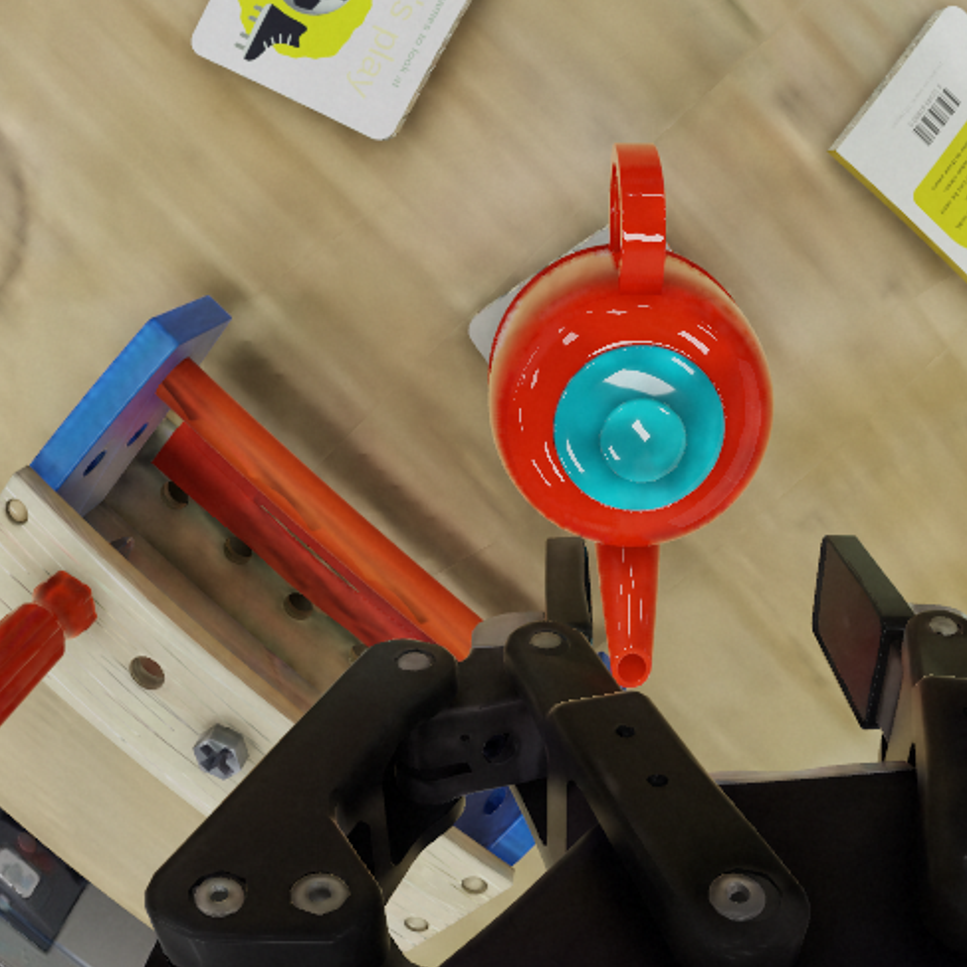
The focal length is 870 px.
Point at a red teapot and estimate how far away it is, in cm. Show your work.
Pixel: (678, 302)
Edges: (509, 476), (760, 344)
Span in pixels = √((760 - 509)² + (476 - 344)²) = 284 px
Real span ≈ 9.6 cm
Distance = focal length × real span / span in pixels = 870 × 9.6 / 284 = 29.4 cm
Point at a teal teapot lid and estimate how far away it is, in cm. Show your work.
Pixel: (658, 397)
Edges: (553, 428), (724, 428)
Span in pixels = 724 - 553 = 171 px
Real span ≈ 5.6 cm
Distance = focal length × real span / span in pixels = 870 × 5.6 / 171 = 28.5 cm
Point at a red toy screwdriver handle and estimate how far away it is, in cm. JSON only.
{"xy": [14, 643], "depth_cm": 24.2}
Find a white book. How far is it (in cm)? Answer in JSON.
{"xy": [932, 147], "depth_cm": 32.7}
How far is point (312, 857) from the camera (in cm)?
7.8
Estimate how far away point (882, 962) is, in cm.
6.5
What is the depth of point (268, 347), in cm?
38.0
